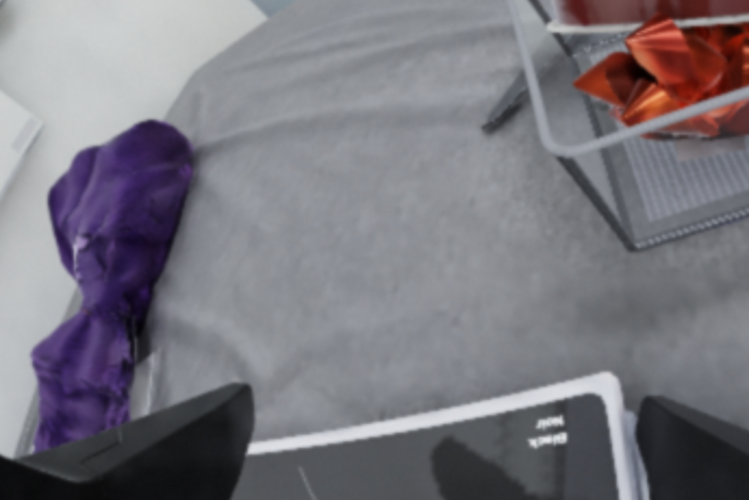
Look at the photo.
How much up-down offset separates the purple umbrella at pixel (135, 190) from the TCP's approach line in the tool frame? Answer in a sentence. The vertical component of the purple umbrella's offset from the gripper axis, in the wrist image, is 1.3 in up.
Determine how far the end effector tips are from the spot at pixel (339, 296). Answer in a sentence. Right now, the spot at pixel (339, 296) is 5.1 in from the gripper tips.
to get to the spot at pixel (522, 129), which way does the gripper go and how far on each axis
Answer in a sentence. The arm brings its fingertips to the spot at pixel (522, 129) by translating the gripper 1.4 in to the right, 2.5 in up and 5.1 in forward.
